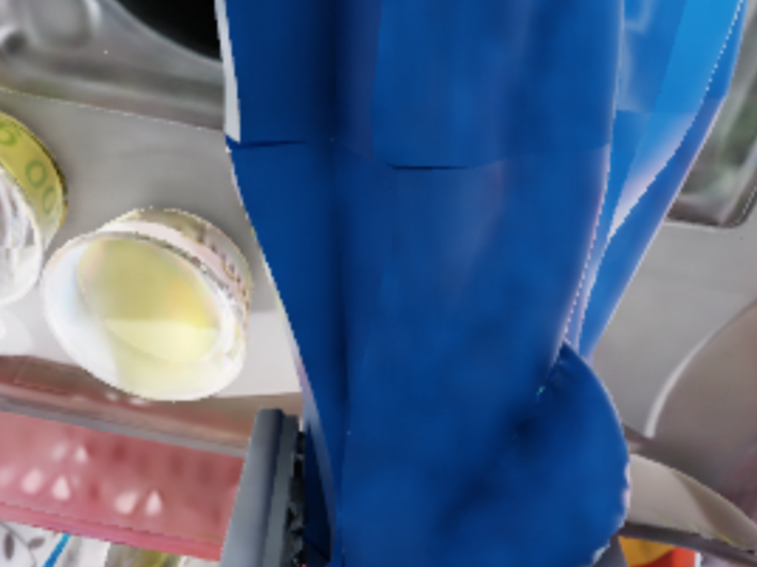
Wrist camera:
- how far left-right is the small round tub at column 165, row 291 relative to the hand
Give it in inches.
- 4.9 inches left
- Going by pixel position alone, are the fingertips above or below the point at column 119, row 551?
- above
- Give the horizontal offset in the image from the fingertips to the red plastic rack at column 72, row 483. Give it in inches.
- 6.9 inches left
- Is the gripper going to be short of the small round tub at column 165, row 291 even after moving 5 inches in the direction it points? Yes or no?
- yes
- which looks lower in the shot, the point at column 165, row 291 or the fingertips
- the fingertips
